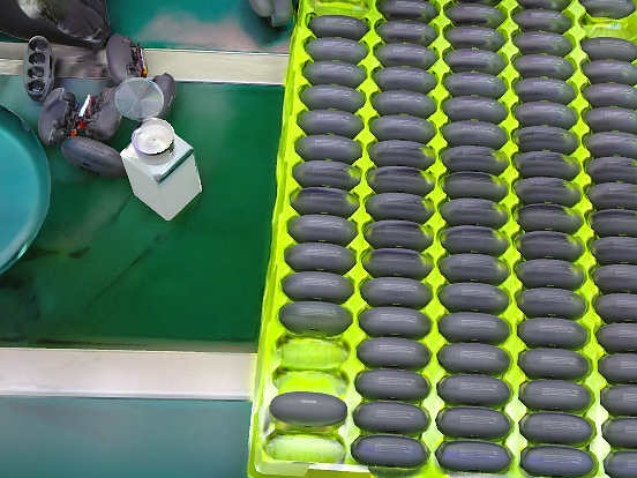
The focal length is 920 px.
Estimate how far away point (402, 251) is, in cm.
89.7
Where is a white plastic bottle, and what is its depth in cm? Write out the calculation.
Pixel: (155, 170)
Edge pixels: (131, 78), (178, 212)
Size in pixels = √((178 - 131)² + (212 - 78)²) = 142 px
Real size ≈ 13.7 cm
Distance = focal length × real size / size in pixels = 920 × 13.7 / 142 = 88.8 cm
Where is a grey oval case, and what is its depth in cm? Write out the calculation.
Pixel: (456, 422)
Edge pixels: (435, 421), (511, 425)
Size in pixels = √((511 - 435)² + (425 - 421)²) = 76 px
Real size ≈ 6.9 cm
Distance = focal length × real size / size in pixels = 920 × 6.9 / 76 = 83.5 cm
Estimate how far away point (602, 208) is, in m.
0.949
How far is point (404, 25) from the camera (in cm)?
100.6
